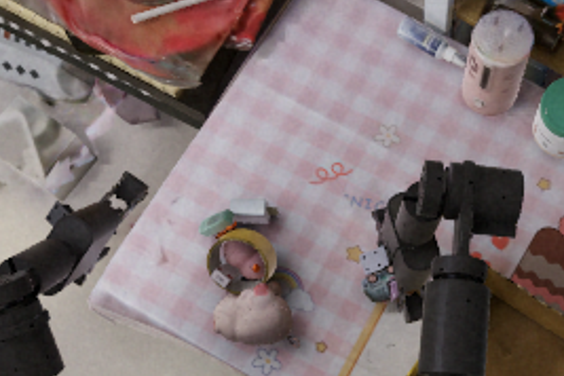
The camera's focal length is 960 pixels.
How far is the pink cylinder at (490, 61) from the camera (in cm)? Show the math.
Real size ≈ 7.6 cm
Edge pixels: (469, 56), (523, 69)
Size in pixels = sqrt((523 - 469)^2 + (69 - 56)^2) = 56 px
Depth = focal length * real size / size in pixels = 960 * 7.6 / 56 = 130.3 cm
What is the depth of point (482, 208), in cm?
95.4
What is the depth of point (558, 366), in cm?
132.4
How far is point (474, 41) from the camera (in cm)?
128.2
